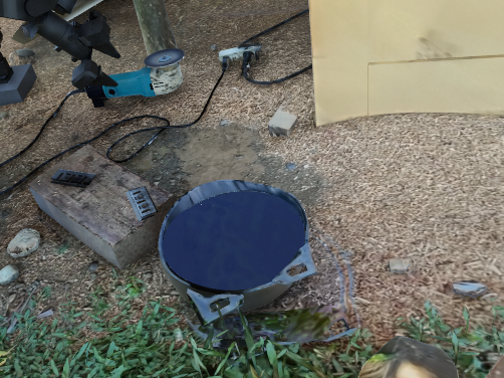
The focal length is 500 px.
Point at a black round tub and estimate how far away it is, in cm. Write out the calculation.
Pixel: (213, 218)
Endpoints: (162, 269), (307, 218)
Apparent span = sqrt((307 - 162)**2 + (269 - 218)**2) = 154 px
Real span ~ 23.7 cm
Distance from the camera = focal length * real span / apparent span = 500 * 23.7 / 154 = 76.9 cm
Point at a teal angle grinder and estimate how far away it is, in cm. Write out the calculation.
Pixel: (165, 61)
Endpoints: (94, 106), (179, 63)
Apparent span = sqrt((179 - 94)**2 + (106 - 63)**2) = 95 px
Real span ~ 24.7 cm
Distance from the camera = focal length * real span / apparent span = 500 * 24.7 / 95 = 130.0 cm
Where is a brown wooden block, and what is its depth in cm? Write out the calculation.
Pixel: (98, 216)
Endpoints: (76, 237), (124, 166)
Apparent span = sqrt((124 - 76)**2 + (237 - 166)**2) = 86 px
Real span ~ 15.8 cm
Distance from the camera = focal length * real span / apparent span = 500 * 15.8 / 86 = 91.9 cm
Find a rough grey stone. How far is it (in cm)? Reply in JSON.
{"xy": [19, 245], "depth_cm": 90.5}
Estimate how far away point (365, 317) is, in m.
0.70
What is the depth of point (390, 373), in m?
0.56
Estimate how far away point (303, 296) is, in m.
0.75
